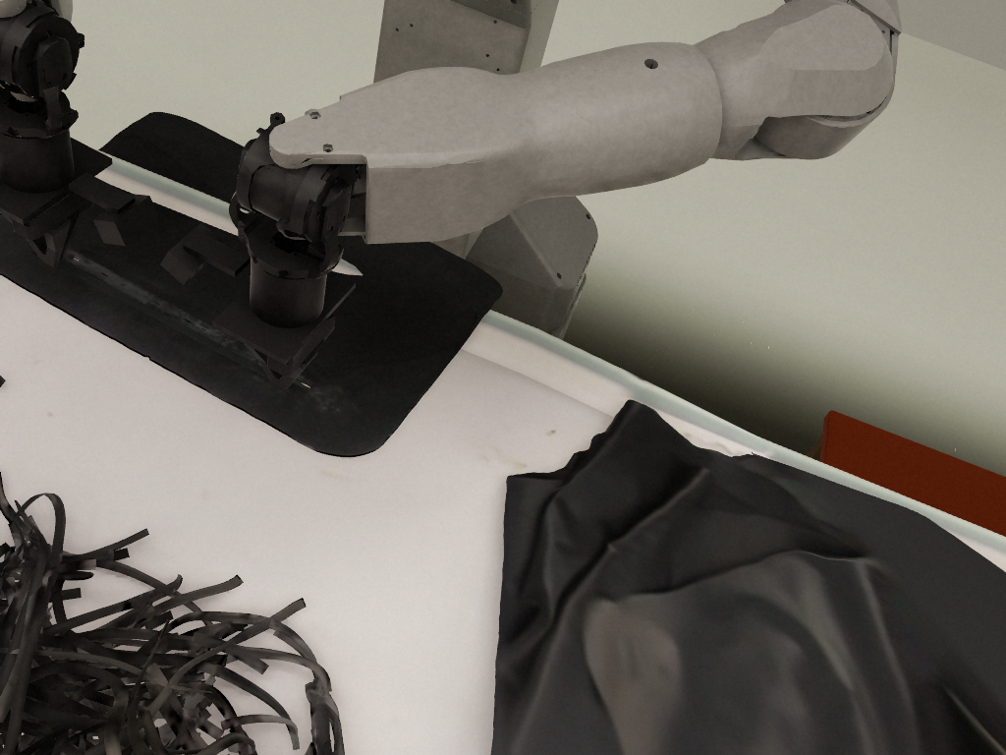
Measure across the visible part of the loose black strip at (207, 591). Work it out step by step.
Real size: about 7.3 cm
Opposite edges: (145, 614), (241, 579)
Size in the image = sqrt((241 - 145)^2 + (614 - 579)^2) = 102 px
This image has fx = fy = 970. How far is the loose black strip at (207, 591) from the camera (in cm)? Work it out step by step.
Distance from the camera = focal length * real size / size in the image = 970 * 7.3 / 102 = 69.4 cm
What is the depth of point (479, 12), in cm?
115.2
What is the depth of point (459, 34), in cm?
118.1
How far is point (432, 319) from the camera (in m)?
0.96
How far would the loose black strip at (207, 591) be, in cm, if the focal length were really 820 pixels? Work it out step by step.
Distance from the camera = focal length * real size / size in the image = 820 * 7.3 / 102 = 58.7 cm
